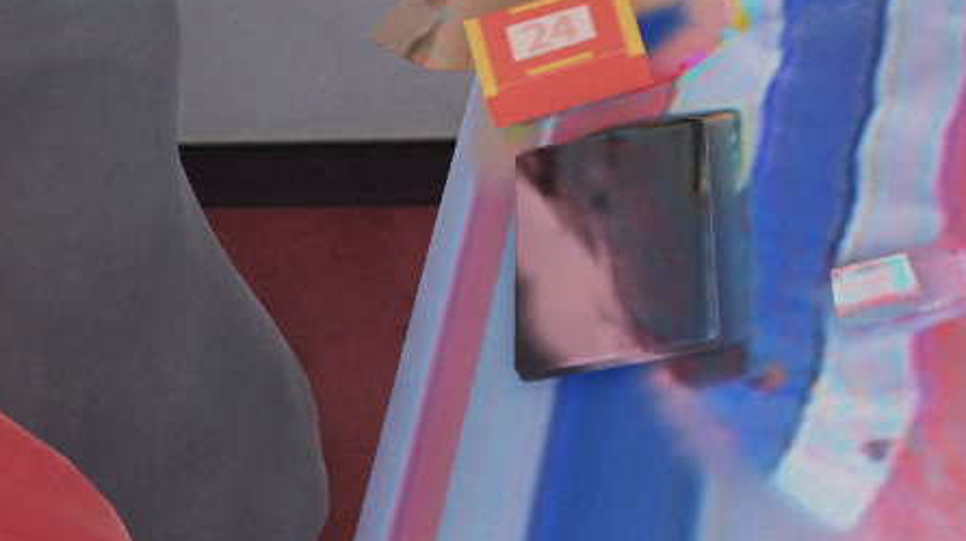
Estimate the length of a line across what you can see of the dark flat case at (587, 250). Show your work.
True size ≈ 10.1 cm
Opposite edges: (515, 256), (714, 242)
Size in pixels = √((714 - 515)² + (256 - 242)²) = 199 px
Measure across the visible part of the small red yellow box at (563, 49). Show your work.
True size ≈ 8.8 cm
Opposite edges: (479, 74), (638, 29)
Size in pixels = √((638 - 479)² + (74 - 29)²) = 165 px
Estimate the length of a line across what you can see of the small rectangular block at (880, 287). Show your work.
True size ≈ 4.0 cm
Opposite edges: (834, 299), (918, 279)
Size in pixels = √((918 - 834)² + (299 - 279)²) = 86 px
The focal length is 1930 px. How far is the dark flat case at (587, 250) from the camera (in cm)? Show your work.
Depth = focal length × true size / size in pixels = 1930 × 10.1 / 199 = 98.0 cm
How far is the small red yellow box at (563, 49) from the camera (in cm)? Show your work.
Depth = focal length × true size / size in pixels = 1930 × 8.8 / 165 = 102.9 cm
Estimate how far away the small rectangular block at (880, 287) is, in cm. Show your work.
Depth = focal length × true size / size in pixels = 1930 × 4.0 / 86 = 89.8 cm
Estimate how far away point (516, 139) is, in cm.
104.6
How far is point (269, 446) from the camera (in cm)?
134.1
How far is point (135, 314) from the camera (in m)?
1.166
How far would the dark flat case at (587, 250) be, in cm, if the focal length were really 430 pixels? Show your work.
Depth = focal length × true size / size in pixels = 430 × 10.1 / 199 = 21.8 cm
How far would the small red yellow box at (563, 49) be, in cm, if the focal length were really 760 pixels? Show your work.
Depth = focal length × true size / size in pixels = 760 × 8.8 / 165 = 40.5 cm
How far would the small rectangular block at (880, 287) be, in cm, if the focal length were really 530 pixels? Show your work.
Depth = focal length × true size / size in pixels = 530 × 4.0 / 86 = 24.7 cm
